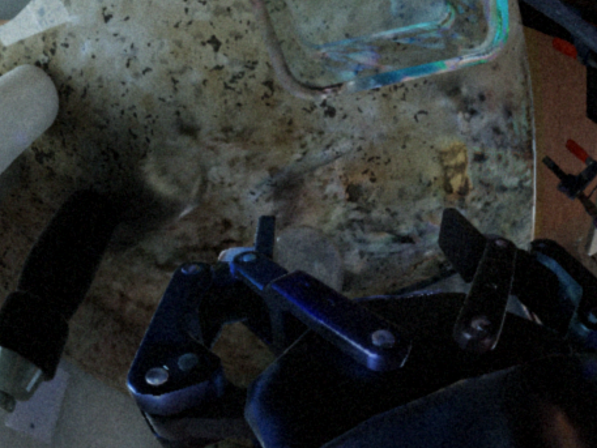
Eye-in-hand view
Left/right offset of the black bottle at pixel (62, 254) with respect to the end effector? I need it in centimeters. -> My estimate is 23.8 centimeters to the left.
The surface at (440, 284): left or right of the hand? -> Easy: right.
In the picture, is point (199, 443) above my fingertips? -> No.
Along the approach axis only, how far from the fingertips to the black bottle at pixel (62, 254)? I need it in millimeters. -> 65 millimeters or so.
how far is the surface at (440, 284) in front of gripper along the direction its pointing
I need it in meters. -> The surface at (440, 284) is 0.182 meters ahead.
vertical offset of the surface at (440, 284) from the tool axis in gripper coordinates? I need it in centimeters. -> It's 17.7 centimeters down in the gripper's frame.
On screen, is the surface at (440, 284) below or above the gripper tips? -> In the camera image, the surface at (440, 284) is below the gripper tips.
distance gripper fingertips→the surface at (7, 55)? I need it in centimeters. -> Approximately 34.9 centimeters.
